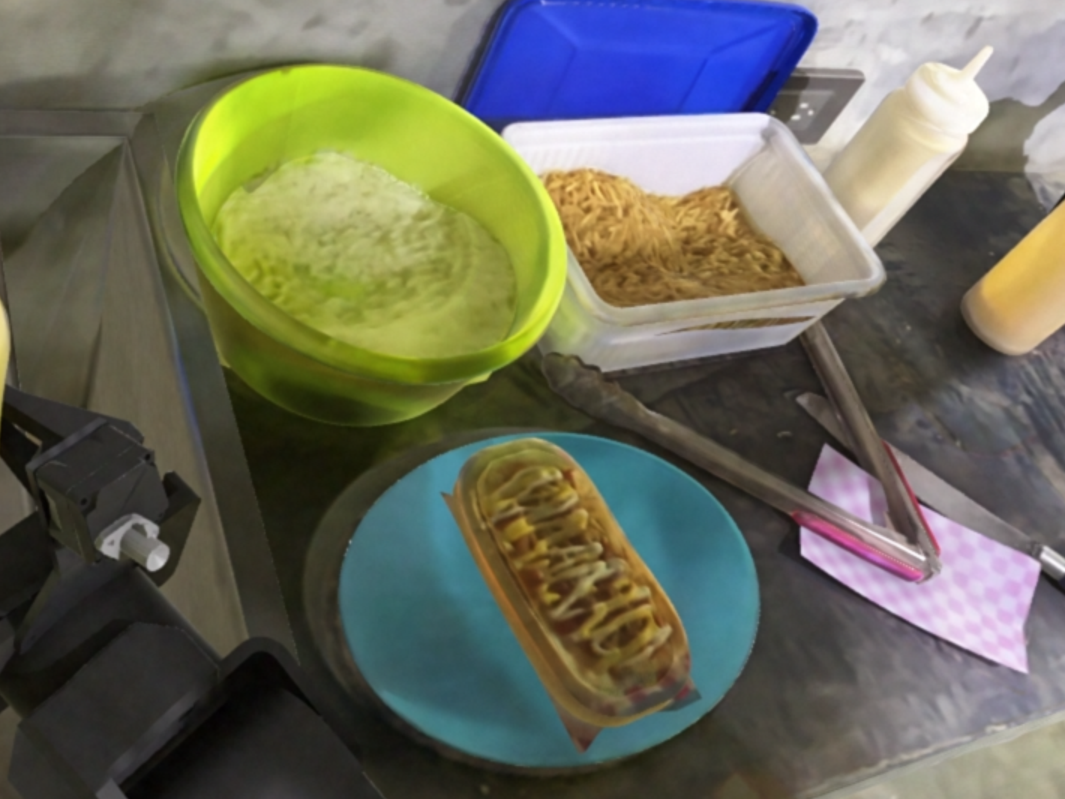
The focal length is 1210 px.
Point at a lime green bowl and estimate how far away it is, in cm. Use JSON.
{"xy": [378, 117], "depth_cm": 82.0}
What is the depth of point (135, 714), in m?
0.348
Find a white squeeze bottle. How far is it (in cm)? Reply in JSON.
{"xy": [896, 143], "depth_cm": 84.9}
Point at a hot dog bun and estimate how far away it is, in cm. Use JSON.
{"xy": [528, 543], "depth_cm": 67.8}
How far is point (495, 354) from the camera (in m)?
0.682
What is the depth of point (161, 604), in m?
0.382
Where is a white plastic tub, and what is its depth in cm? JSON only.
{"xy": [779, 191], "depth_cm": 93.3}
